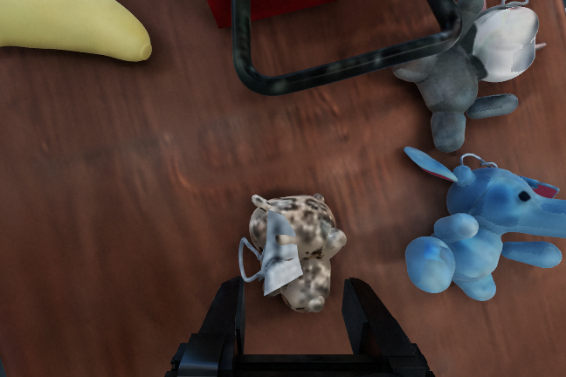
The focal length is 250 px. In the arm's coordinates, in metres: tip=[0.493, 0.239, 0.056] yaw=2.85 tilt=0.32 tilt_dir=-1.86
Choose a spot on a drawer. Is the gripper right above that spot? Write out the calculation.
Drawer: pixel (449, 17)
Where the gripper would land: (293, 278)
Gap right in the picture ≈ 0.064 m
Gap up in the picture ≈ 0.130 m
Picture right, in the arm's axes = (cos(yaw), sin(yaw)) = (cos(2.85), sin(2.85)) = (-0.958, 0.287)
Picture up, in the arm's axes = (-sin(yaw), cos(yaw)) = (-0.287, -0.958)
Move = gap right × picture right + gap up × picture up = 0.064 × (-0.958, 0.287) + 0.130 × (-0.287, -0.958) = (-0.099, -0.106) m
New position = tip + move = (0.493, 0.239) + (-0.099, -0.106) = (0.394, 0.133) m
Distance to move = √((-0.099)² + (-0.106)²) = 0.145 m
Lined up (within 0.02 m)? 0.145 ≥ 0.02, so no
